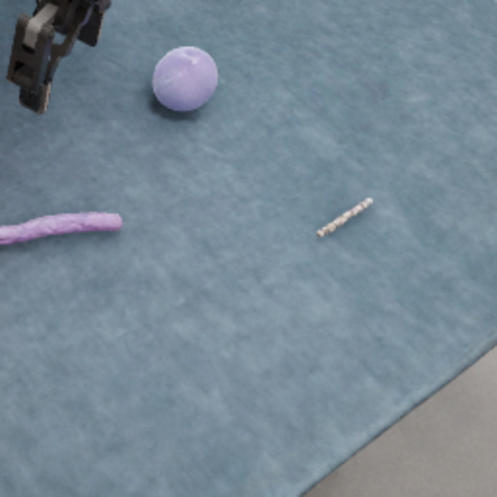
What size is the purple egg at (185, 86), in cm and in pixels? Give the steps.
True size ≈ 6.1 cm
Edges: (185, 46), (185, 110)
Apparent size = 110 − 46 = 64 px
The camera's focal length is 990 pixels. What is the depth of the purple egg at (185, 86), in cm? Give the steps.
Depth = focal length × true size ÷ apparent size = 990 × 6.1 ÷ 64 = 94.4 cm
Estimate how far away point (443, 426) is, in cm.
172.2
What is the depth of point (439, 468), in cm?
166.9
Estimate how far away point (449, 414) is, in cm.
174.0
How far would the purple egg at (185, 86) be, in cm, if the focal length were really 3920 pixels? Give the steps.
Depth = focal length × true size ÷ apparent size = 3920 × 6.1 ÷ 64 = 373.6 cm
